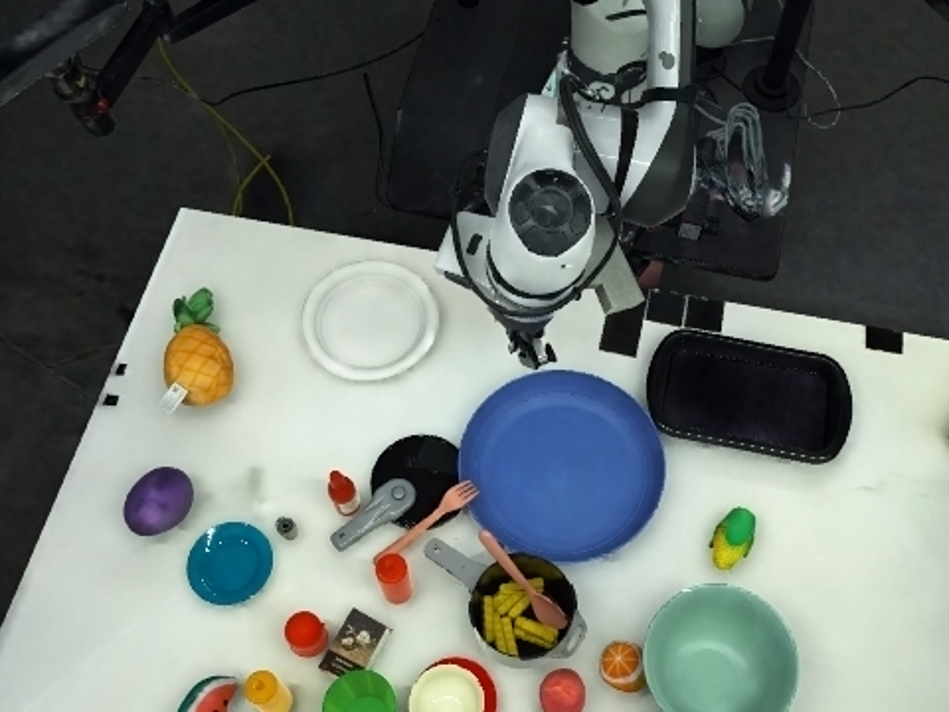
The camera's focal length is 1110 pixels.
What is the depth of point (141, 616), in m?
1.272
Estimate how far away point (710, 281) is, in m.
2.404
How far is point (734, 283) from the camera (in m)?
2.404
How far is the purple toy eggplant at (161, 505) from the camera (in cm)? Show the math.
Real size: about 6.8 cm
Edges: (141, 476), (174, 525)
Size in the image = sqrt((174 - 141)^2 + (525 - 476)^2) = 59 px
Distance from the camera = focal length * real size / size in the image = 1110 * 6.8 / 59 = 127.9 cm
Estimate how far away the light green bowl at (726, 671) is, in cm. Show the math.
Real size: about 16.6 cm
Edges: (642, 647), (796, 647)
Size in the image = 796 - 642 = 154 px
Distance from the camera = focal length * real size / size in the image = 1110 * 16.6 / 154 = 119.6 cm
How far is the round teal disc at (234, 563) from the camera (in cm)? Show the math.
Real size: about 9.8 cm
Edges: (187, 563), (272, 563)
Size in the image = 272 - 187 = 85 px
Distance from the camera = focal length * real size / size in the image = 1110 * 9.8 / 85 = 128.0 cm
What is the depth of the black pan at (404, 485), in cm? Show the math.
Real size: about 15.5 cm
Edges: (362, 537), (444, 439)
Size in the image = sqrt((444 - 362)^2 + (537 - 439)^2) = 128 px
Distance from the camera = focal length * real size / size in the image = 1110 * 15.5 / 128 = 134.4 cm
